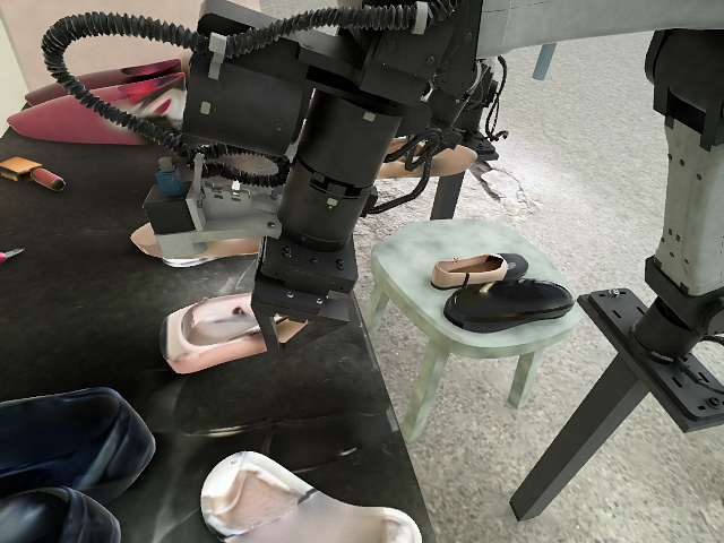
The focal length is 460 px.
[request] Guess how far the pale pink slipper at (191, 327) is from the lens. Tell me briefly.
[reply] Close to 54.4 centimeters.
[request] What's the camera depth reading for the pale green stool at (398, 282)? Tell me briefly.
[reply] Looks like 87.6 centimeters.
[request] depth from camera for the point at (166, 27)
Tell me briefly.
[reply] 21.0 centimeters, roughly.
